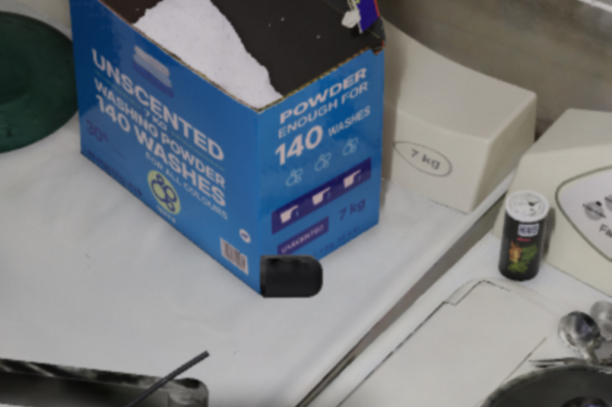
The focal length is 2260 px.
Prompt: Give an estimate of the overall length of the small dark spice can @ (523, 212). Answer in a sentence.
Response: Judging from the image, the small dark spice can @ (523, 212) is about 0.10 metres long.

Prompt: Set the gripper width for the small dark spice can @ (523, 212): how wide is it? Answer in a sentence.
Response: To grasp the small dark spice can @ (523, 212), the gripper must open about 0.04 metres.

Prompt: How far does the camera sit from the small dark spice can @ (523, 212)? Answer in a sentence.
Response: In camera coordinates, the small dark spice can @ (523, 212) has a depth of 2.19 metres.

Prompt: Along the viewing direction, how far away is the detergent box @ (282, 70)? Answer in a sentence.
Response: The camera sees the detergent box @ (282, 70) at a depth of 2.32 metres.

